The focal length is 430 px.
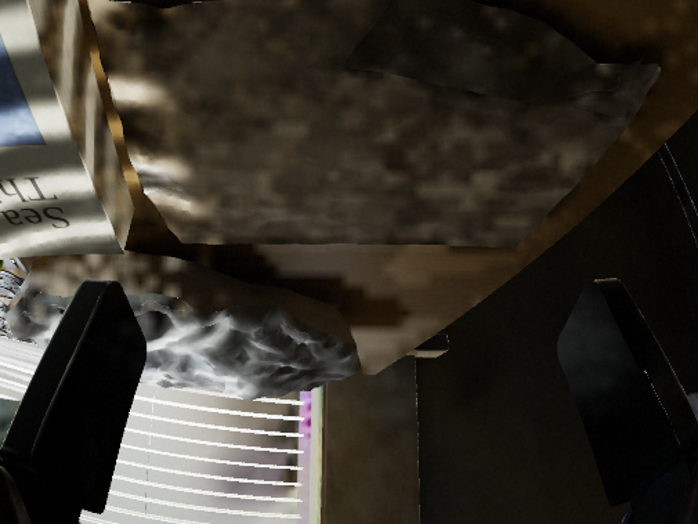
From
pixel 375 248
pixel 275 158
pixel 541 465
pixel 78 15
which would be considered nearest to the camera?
pixel 78 15

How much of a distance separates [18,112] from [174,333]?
0.466 ft

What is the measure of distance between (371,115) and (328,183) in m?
0.035

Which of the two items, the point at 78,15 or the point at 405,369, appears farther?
the point at 405,369

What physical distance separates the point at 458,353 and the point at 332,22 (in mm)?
555

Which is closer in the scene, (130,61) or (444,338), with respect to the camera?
(130,61)

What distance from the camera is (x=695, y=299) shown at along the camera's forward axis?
70.6 cm

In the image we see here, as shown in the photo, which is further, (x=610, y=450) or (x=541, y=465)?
(x=541, y=465)

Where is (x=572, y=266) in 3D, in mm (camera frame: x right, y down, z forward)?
(395, 16, 696)

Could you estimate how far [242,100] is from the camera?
109mm

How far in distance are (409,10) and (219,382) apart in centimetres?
25.2

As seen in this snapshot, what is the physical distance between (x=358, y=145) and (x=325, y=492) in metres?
0.455

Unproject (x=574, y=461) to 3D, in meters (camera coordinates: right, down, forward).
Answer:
(0.335, 0.307, 0.547)

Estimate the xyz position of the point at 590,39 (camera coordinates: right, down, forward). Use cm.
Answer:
(6.7, -5.8, 9.4)

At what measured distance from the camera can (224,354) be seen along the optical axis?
0.251 meters

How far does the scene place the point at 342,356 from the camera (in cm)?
26.1

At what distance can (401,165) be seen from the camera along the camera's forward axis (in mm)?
135

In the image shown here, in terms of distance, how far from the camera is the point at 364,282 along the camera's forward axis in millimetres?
244

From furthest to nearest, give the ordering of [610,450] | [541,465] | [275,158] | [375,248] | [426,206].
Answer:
[541,465]
[375,248]
[426,206]
[275,158]
[610,450]

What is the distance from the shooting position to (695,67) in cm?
9.7

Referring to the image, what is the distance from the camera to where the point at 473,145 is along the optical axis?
12.7cm

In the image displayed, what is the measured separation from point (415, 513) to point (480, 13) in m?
0.532

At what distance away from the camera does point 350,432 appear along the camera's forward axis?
1.633ft
